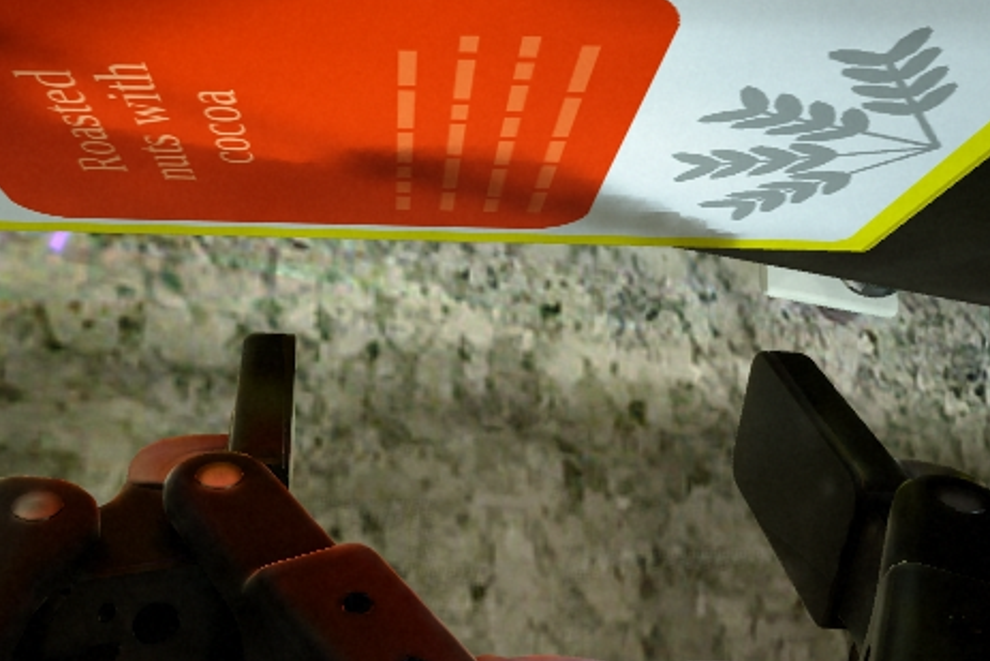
How much does the wrist need to advance for the fingertips to be even with the point at (482, 300)?
Answer: Approx. 8.2 in
